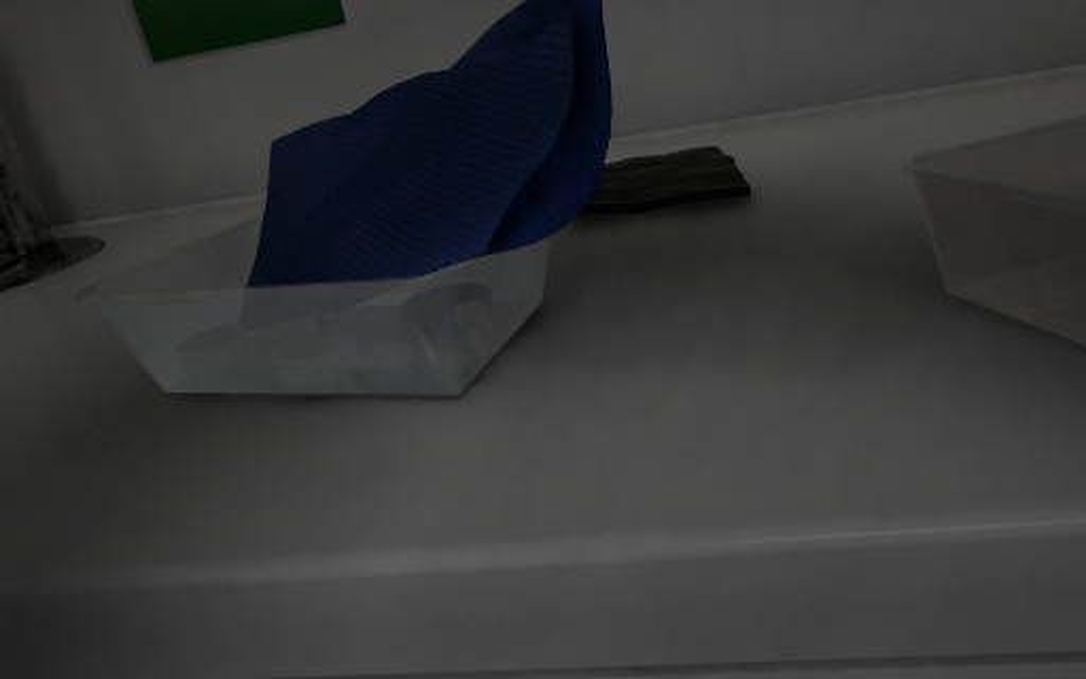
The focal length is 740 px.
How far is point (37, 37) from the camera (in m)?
0.72
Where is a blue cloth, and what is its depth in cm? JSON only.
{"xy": [361, 185], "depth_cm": 30.4}
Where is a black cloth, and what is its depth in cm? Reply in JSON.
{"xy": [622, 189], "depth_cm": 47.0}
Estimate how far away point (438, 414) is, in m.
0.24
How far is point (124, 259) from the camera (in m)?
0.58
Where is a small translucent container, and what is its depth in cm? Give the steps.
Pixel: (219, 334)
Edges: (76, 300), (534, 313)
Size in pixels = sqrt((534 - 76)^2 + (313 - 300)^2) = 458 px
True size: about 16.9 cm
Distance = focal length * true size / size in pixels = 740 * 16.9 / 458 = 27.3 cm
